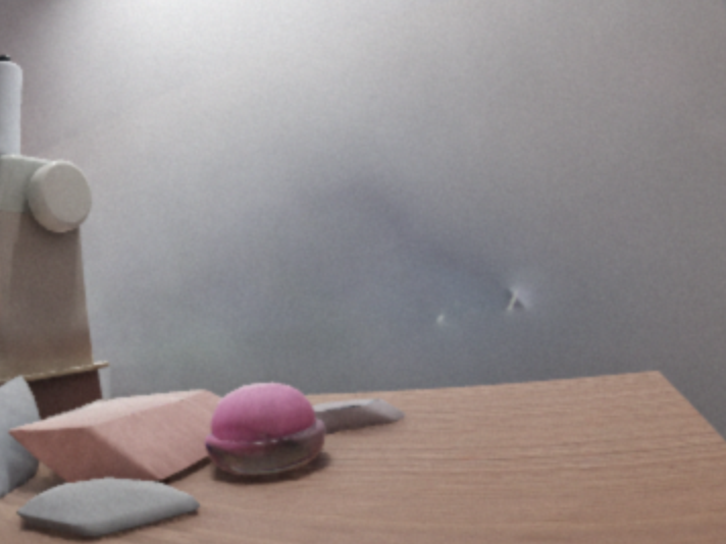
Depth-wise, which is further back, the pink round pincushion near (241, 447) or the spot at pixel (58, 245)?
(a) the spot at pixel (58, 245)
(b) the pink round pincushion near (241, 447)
(a) the spot at pixel (58, 245)
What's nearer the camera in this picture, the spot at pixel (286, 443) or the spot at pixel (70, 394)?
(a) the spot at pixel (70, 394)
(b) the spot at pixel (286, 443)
(b) the spot at pixel (286, 443)
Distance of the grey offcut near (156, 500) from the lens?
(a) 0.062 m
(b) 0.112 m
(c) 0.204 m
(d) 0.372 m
(c) 0.204 m
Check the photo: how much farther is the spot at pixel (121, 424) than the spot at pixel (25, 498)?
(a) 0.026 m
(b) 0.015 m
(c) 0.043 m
(c) 0.043 m
